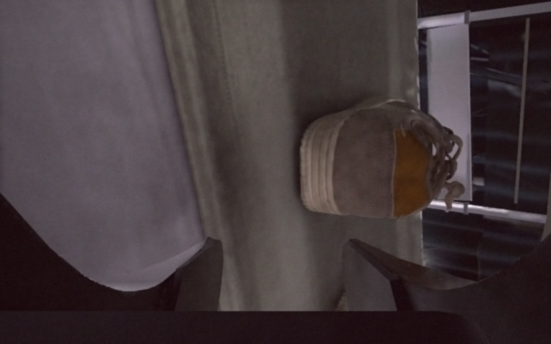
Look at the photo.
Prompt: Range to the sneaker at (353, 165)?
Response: Approximately 20.0 cm.

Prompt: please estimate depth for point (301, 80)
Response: Approximately 22.4 cm.

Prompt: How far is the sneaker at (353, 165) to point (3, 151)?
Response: Approximately 14.7 cm.

